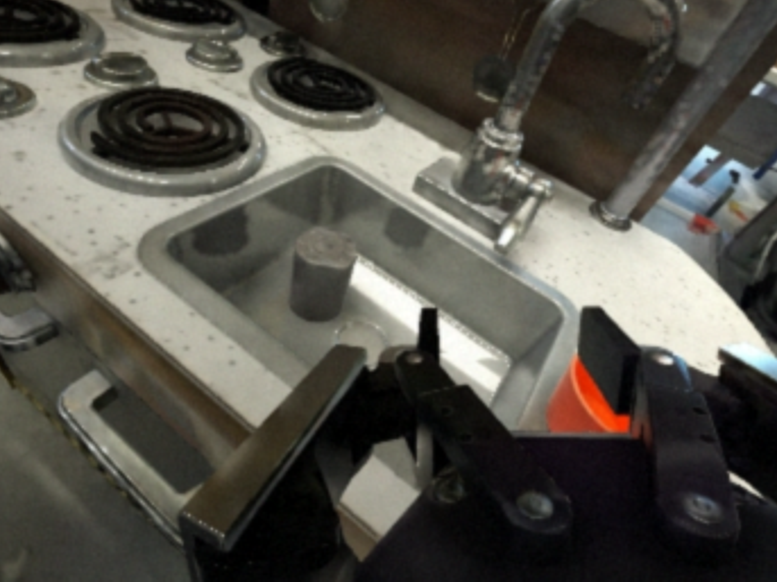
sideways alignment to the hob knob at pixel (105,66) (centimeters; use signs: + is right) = -29.7
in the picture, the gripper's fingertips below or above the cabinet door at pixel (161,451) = above
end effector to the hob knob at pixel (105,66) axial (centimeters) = 21.8
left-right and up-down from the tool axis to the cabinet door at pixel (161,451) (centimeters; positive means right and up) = [-23.7, -17.2]
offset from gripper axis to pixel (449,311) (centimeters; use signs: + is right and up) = [-1.2, -8.0]
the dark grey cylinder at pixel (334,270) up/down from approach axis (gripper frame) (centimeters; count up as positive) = -2.2
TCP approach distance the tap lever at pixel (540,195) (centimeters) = 17.6
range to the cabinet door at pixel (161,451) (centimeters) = 33.7
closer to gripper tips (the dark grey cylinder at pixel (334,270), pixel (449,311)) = dark grey cylinder at pixel (334,270)
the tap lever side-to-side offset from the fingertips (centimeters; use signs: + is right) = 5.4
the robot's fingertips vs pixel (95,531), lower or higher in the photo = higher
